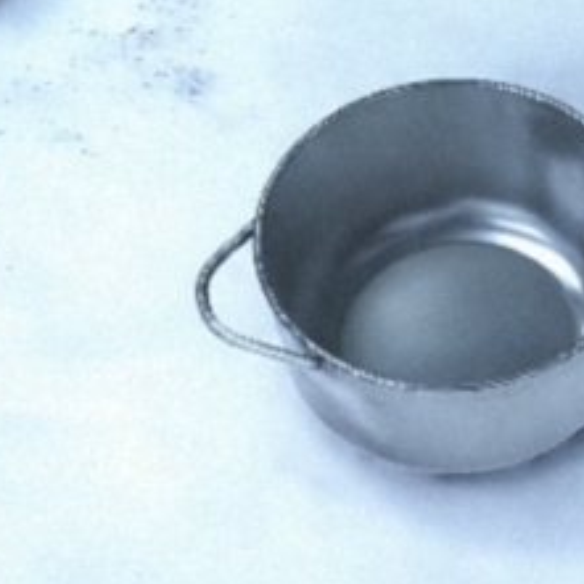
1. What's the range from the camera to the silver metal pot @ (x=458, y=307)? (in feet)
~4.0 feet
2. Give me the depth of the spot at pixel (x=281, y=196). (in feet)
~3.9 feet
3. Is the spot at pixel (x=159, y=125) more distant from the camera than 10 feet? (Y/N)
N
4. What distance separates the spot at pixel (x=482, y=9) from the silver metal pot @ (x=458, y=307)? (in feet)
~0.4 feet
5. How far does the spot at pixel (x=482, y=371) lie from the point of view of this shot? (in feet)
~3.9 feet
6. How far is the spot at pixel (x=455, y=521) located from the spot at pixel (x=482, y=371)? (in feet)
~0.2 feet
